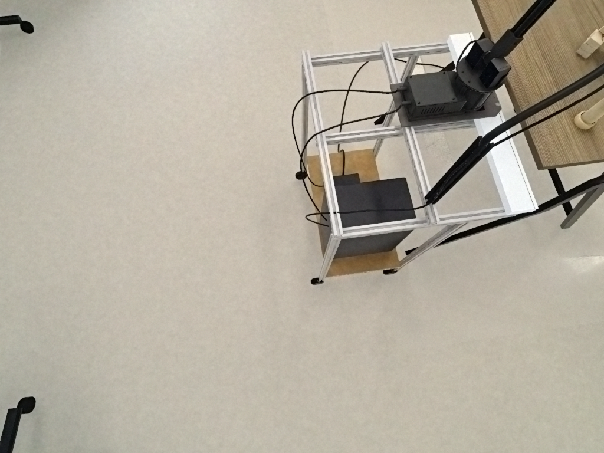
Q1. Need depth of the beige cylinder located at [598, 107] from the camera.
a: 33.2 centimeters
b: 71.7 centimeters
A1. b

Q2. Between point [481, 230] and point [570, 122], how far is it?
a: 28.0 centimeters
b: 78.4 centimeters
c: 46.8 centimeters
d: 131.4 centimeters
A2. c

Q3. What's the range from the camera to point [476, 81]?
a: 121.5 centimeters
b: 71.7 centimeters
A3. b

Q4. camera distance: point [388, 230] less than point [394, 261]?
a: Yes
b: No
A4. a

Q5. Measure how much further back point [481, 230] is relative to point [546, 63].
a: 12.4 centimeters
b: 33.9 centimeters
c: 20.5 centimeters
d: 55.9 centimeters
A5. b

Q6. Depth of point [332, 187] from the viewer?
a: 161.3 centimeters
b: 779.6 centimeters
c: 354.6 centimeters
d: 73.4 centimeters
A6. d

